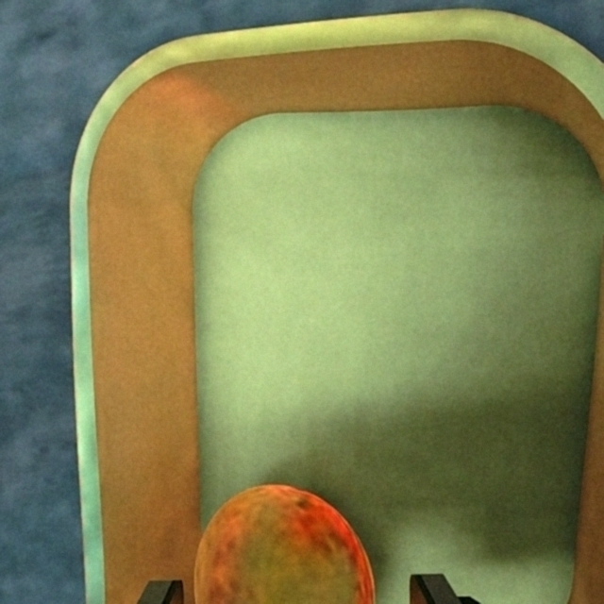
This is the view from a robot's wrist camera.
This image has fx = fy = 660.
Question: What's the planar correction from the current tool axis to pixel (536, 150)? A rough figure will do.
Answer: It's 6 cm right and 11 cm up in the gripper's frame.

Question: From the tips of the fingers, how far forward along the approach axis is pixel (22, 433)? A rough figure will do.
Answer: 9 cm from the fingertips.

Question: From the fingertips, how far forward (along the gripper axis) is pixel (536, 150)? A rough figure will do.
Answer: 2 cm in the pointing direction.

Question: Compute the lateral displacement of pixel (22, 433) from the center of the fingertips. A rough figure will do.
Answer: I'd say 9 cm left.

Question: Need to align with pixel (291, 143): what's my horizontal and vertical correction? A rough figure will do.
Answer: Move 0 cm left and 11 cm up.

